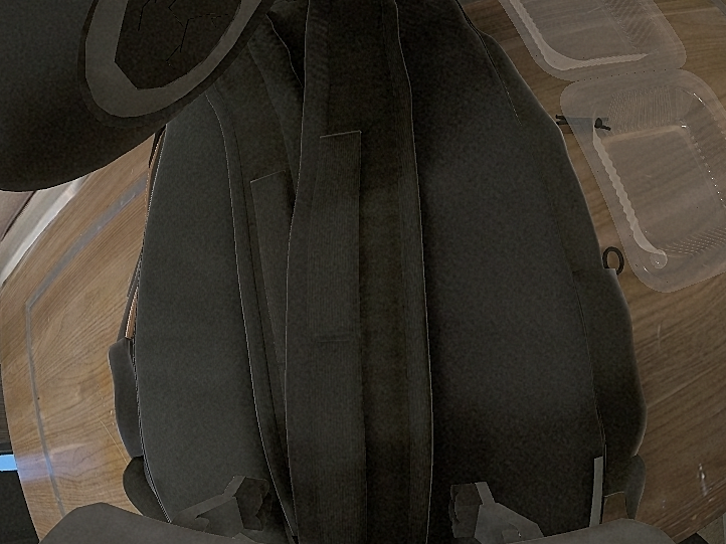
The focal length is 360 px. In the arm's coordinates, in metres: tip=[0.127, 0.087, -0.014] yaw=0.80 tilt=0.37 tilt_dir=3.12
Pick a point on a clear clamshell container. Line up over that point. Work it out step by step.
Clear clamshell container: pixel (689, 229)
Where the gripper would land: (372, 480)
Error right in the image ≈ 0.203 m
Error up in the image ≈ 0.134 m
Image right, in the arm's axes = (cos(yaw), sin(yaw)) = (cos(0.80), sin(0.80)) = (0.697, 0.717)
Image up, in the arm's axes = (-sin(yaw), cos(yaw)) = (-0.717, 0.697)
Move = error right * image right + error up * image up = 0.203 * (0.697, 0.717) + 0.134 * (-0.717, 0.697) = (0.045, 0.239) m
New position = tip + move = (0.127, 0.087) + (0.045, 0.239) = (0.172, 0.326) m
Distance to move = sqrt(0.045^2 + 0.239^2) = 0.243 m
Lined up before the move (within 0.02 m)? 0.243 >= 0.02, so no
